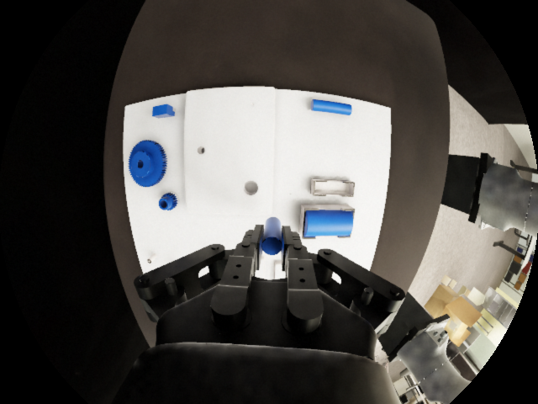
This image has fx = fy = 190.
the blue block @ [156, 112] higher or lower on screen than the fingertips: Higher
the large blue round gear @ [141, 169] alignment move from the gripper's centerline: Left by 166 mm, then up by 59 mm
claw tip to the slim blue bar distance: 163 mm
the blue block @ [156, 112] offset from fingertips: Left by 137 mm, then up by 126 mm, then forward by 49 mm
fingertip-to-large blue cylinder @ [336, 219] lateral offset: Right by 73 mm
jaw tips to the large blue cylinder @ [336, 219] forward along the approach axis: 59 mm
